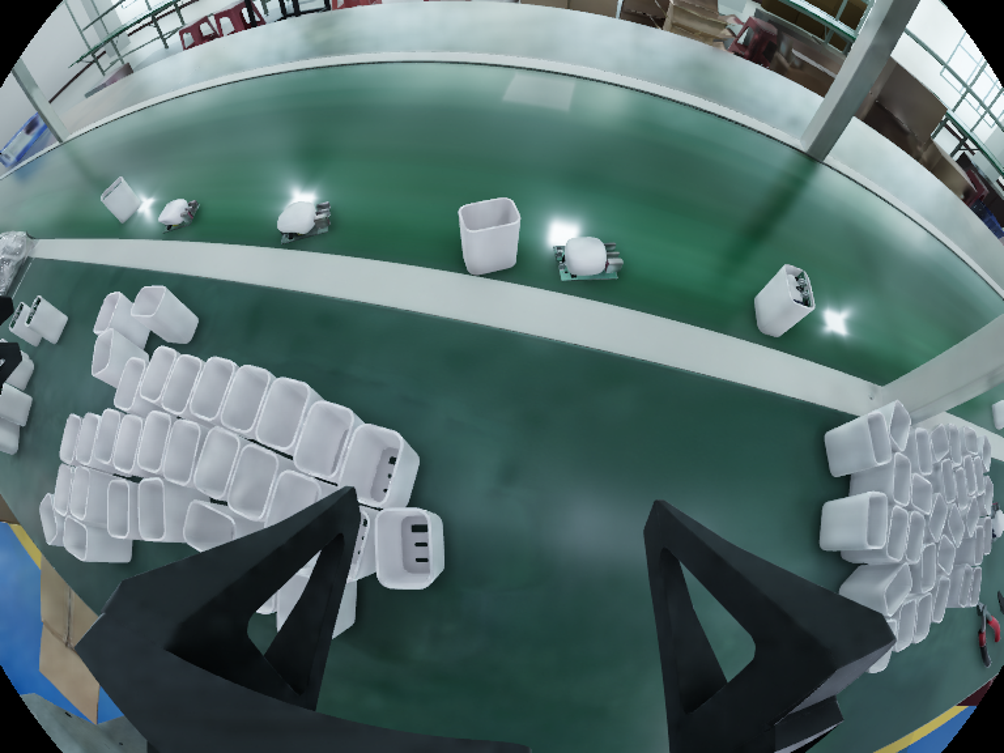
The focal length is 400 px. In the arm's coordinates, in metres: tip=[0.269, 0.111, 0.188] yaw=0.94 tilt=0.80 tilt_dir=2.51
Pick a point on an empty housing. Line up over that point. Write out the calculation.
Empty housing: pixel (241, 413)
Where the gripper would land: (497, 521)
Offset right in the picture ≈ -0.175 m
Offset up in the picture ≈ 0.045 m
Picture right, in the arm's axes = (cos(yaw), sin(yaw)) = (cos(0.94), sin(0.94)) = (0.590, 0.808)
Picture up, in the arm's axes = (-sin(yaw), cos(yaw)) = (-0.808, 0.590)
Move = offset right · picture right + offset up · picture up = -0.175 · (0.590, 0.808) + 0.045 · (-0.808, 0.590) = (-0.140, -0.115) m
Goal = tip + move = (0.269, 0.111) + (-0.140, -0.115) = (0.129, -0.004) m
Distance to move = √((-0.140)² + (-0.115)²) = 0.181 m
Lined up to begin with (within 0.02 m)? 0.181 ≥ 0.02, so no
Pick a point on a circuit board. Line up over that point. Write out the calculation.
Circuit board: pixel (575, 263)
Where the gripper would land: (497, 521)
Offset right in the picture ≈ 0.048 m
Offset up in the picture ≈ 0.194 m
Picture right, in the arm's axes = (cos(yaw), sin(yaw)) = (cos(0.94), sin(0.94)) = (0.590, 0.808)
Picture up, in the arm's axes = (-sin(yaw), cos(yaw)) = (-0.808, 0.590)
Move = offset right · picture right + offset up · picture up = 0.048 · (0.590, 0.808) + 0.194 · (-0.808, 0.590) = (-0.128, 0.153) m
Goal = tip + move = (0.269, 0.111) + (-0.128, 0.153) = (0.141, 0.264) m
Distance to move = √((-0.128)² + 0.153²) = 0.199 m
Lined up to begin with (within 0.02 m)? 0.199 ≥ 0.02, so no
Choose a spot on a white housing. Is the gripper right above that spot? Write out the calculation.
White housing: pixel (785, 296)
Where the gripper would land: (497, 521)
Offset right in the picture ≈ 0.223 m
Offset up in the picture ≈ 0.170 m
Picture right, in the arm's axes = (cos(yaw), sin(yaw)) = (cos(0.94), sin(0.94)) = (0.590, 0.808)
Picture up, in the arm's axes = (-sin(yaw), cos(yaw)) = (-0.808, 0.590)
Move = offset right · picture right + offset up · picture up = 0.223 · (0.590, 0.808) + 0.170 · (-0.808, 0.590) = (-0.006, 0.280) m
Goal = tip + move = (0.269, 0.111) + (-0.006, 0.280) = (0.263, 0.391) m
Distance to move = √((-0.006)² + 0.280²) = 0.280 m
Lined up (within 0.02 m)? 0.280 ≥ 0.02, so no
